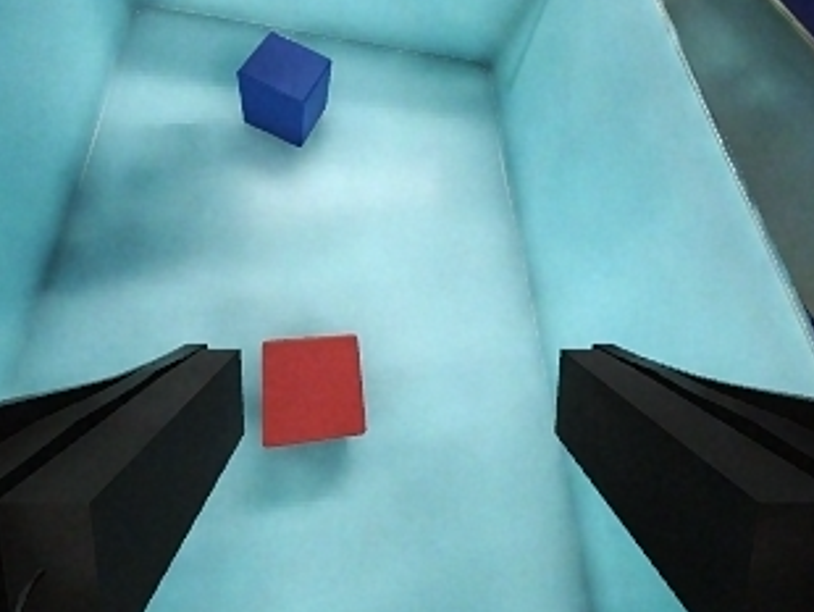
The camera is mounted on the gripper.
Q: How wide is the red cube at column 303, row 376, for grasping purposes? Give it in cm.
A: 3.3
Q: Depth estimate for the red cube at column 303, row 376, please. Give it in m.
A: 0.132
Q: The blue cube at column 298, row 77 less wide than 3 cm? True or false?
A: false
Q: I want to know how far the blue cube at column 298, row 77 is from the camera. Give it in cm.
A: 18.3
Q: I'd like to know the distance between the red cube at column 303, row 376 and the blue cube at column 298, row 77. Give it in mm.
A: 135
